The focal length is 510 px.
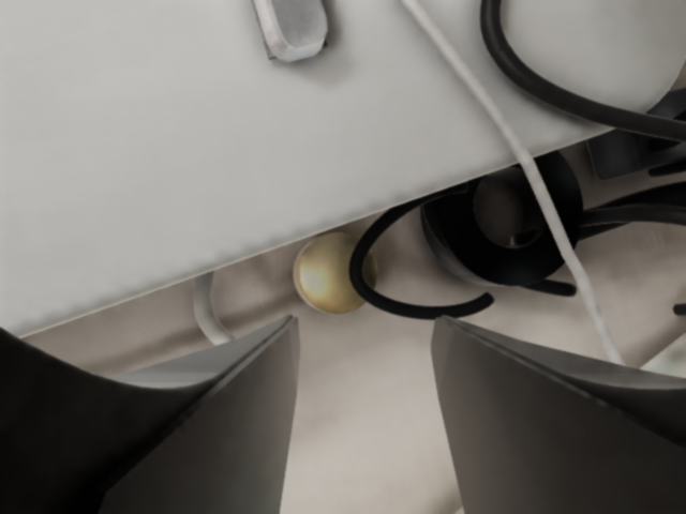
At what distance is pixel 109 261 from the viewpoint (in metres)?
0.130

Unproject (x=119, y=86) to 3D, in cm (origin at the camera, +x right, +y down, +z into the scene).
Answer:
(-5.8, -4.4, 13.2)

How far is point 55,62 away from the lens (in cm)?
13.0

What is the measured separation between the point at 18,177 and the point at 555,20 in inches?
6.30

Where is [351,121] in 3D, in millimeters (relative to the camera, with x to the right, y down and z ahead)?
(2, -38, 144)

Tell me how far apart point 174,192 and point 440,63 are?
85 millimetres

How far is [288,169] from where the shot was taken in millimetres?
140

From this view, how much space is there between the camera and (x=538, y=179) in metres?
0.153

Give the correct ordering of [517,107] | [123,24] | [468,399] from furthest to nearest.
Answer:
[517,107], [123,24], [468,399]

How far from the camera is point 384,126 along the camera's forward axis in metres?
0.146

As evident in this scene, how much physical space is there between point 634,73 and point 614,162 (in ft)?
0.186

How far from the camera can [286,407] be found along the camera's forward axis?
0.099 m

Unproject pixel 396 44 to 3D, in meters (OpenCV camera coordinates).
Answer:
(0.015, -0.062, 0.148)

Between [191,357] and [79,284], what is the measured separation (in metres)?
0.078

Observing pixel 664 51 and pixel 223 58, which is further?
pixel 664 51

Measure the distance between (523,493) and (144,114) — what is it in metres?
0.122

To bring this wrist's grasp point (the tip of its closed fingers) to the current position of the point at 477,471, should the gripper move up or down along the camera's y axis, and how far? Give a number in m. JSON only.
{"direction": "down", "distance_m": 0.019}

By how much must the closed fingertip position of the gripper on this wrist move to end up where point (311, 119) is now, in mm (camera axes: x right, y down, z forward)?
(-14, -56, 22)

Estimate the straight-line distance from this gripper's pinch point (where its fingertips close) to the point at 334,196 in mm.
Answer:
41

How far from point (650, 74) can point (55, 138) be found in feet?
0.585

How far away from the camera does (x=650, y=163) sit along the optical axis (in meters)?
0.202

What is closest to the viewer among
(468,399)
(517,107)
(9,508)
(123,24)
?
(9,508)

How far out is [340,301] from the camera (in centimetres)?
18.5

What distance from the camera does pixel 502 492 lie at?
0.243ft

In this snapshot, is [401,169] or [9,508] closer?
[9,508]

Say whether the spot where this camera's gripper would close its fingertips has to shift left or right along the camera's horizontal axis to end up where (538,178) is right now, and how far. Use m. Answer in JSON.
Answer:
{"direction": "right", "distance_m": 0.053}

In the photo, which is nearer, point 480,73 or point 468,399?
point 468,399
